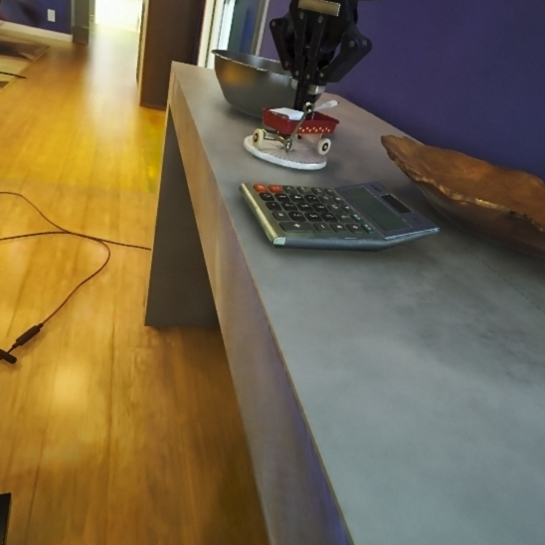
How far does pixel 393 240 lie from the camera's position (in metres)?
0.343

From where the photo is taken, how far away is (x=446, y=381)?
23.4 cm

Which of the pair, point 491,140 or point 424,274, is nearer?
point 424,274

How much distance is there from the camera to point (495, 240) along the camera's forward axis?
437mm

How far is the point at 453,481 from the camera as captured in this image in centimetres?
18.1

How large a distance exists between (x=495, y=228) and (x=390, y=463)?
1.016 ft

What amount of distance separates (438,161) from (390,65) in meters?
0.494

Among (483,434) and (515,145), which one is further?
(515,145)

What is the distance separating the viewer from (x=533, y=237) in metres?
0.387

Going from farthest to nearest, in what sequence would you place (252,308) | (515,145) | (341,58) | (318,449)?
(515,145)
(341,58)
(252,308)
(318,449)

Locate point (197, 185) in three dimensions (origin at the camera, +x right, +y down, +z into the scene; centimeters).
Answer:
(-9.0, -10.5, 51.7)

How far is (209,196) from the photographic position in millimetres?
440

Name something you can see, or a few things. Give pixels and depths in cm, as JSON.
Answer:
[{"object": "wooden tray", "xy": [498, 195], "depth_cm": 52.6}, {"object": "red cart", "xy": [318, 131], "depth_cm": 51.9}, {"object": "silver calculator", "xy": [383, 217], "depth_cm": 36.5}]

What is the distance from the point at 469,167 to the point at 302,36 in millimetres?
267

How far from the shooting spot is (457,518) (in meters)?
0.167

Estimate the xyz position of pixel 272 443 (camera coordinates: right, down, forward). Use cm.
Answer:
(0.0, 8.8, 22.9)

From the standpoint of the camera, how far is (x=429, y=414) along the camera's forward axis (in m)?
0.211

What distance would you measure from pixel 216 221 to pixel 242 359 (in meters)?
0.154
